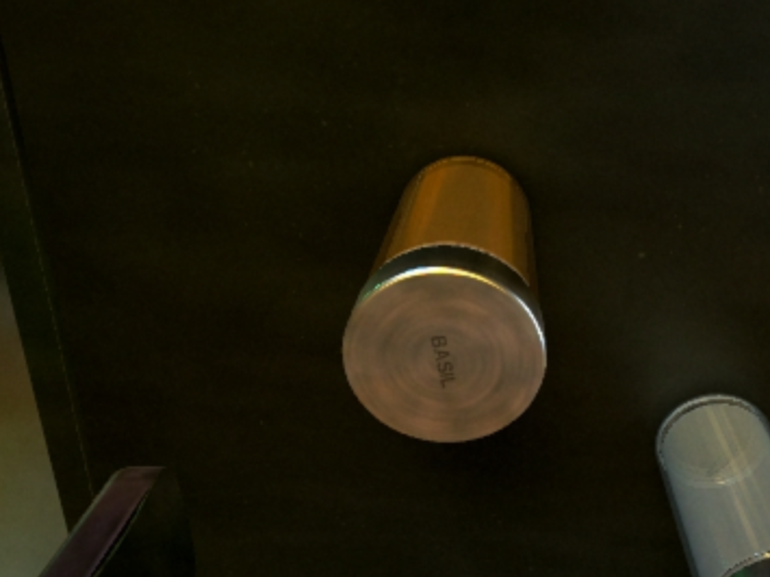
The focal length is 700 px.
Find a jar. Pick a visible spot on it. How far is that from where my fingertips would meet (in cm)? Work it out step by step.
Where the fingertips would meet: at (489, 456), depth: about 10.9 cm
Jar: at (493, 204), depth: about 18.8 cm
Forward = object depth - fingertip depth = 18.8 - 10.9 = 7.9 cm
Right of the fingertips: about 0.1 cm
Down from the fingertips: about -4.3 cm
Straight-line distance = sqrt(forward^2 + right^2 + down^2) = sqrt(7.9^2 + 0.1^2 + (-4.3)^2) = 9.0 cm
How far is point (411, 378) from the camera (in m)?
0.15
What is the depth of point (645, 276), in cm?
24.4
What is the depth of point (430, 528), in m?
0.29
